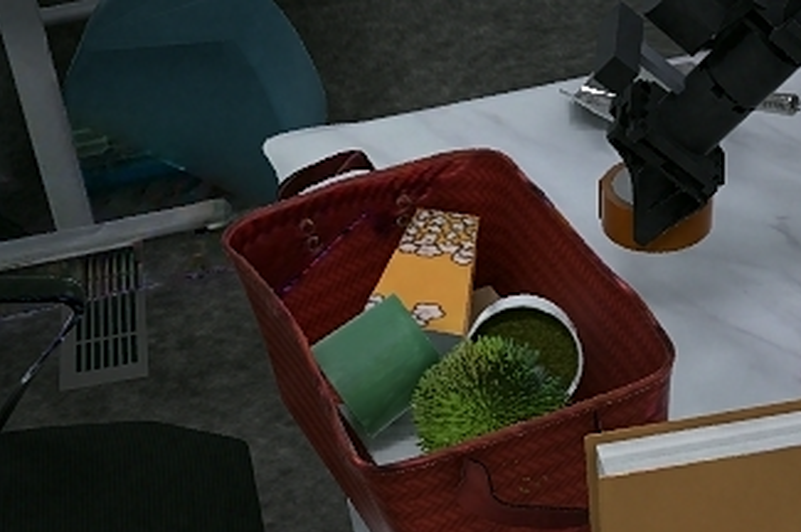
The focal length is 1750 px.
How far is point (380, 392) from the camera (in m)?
1.292
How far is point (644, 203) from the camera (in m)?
1.437
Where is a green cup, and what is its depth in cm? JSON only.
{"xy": [393, 346], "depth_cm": 128.7}
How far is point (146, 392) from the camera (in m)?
2.719
